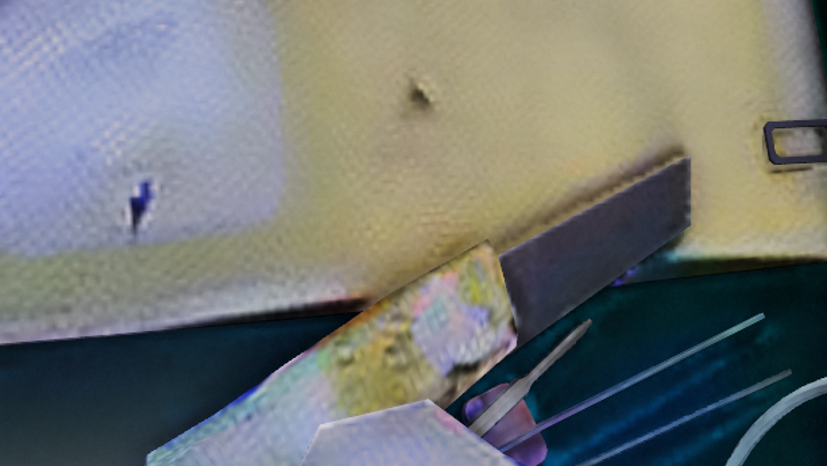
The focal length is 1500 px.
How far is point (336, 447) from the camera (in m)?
0.268
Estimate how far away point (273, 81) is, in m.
0.289
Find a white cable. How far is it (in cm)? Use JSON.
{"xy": [741, 454], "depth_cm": 27.9}
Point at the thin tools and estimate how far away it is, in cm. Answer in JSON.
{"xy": [563, 413], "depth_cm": 28.2}
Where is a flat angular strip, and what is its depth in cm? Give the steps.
Pixel: (462, 315)
Edges: (394, 290), (462, 392)
Size in pixels = √((462 - 394)² + (392 - 290)²) = 123 px
Real size ≈ 2.3 cm
Distance = focal length · real size / size in pixels = 1500 · 2.3 / 123 = 28.0 cm
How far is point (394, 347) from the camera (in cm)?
27.5
